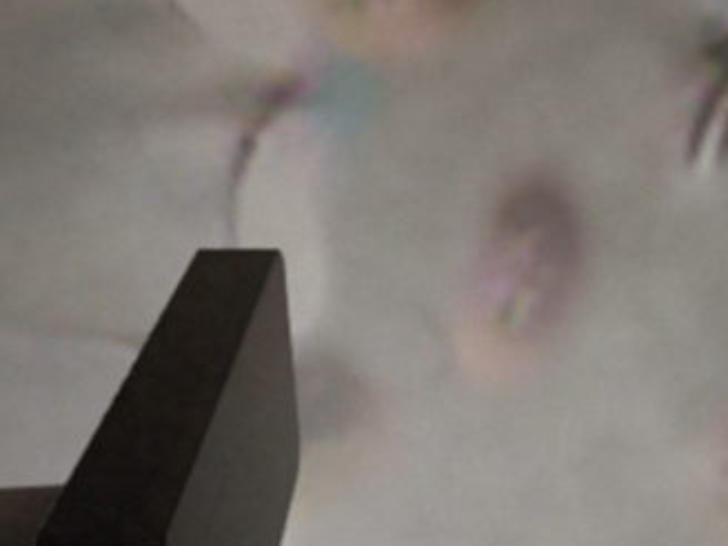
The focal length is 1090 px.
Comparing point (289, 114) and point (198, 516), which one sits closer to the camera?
point (198, 516)

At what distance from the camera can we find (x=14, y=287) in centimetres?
19.3

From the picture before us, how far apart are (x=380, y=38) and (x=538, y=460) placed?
8.0 centimetres

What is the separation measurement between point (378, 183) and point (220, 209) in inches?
1.08

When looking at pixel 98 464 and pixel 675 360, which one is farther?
pixel 675 360

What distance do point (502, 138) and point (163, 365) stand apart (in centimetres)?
12.5

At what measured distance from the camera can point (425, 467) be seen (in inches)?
7.76

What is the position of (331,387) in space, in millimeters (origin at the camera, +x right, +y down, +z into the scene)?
(-6, 20, 195)

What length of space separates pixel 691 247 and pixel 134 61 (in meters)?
0.102

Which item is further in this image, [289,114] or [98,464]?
[289,114]

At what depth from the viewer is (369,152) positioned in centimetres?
18.8

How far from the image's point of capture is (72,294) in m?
0.193

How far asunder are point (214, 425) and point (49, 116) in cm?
13.4

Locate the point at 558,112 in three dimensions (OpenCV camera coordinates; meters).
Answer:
(0.034, -0.028, 0.186)

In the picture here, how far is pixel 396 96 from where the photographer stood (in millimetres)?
186

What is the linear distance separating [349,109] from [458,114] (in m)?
0.019

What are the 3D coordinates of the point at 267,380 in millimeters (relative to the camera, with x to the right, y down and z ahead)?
(-7, 8, 82)

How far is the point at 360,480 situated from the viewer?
0.649 feet

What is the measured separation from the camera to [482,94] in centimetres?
18.6

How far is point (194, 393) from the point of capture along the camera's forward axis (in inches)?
2.68

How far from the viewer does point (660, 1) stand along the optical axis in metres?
0.183
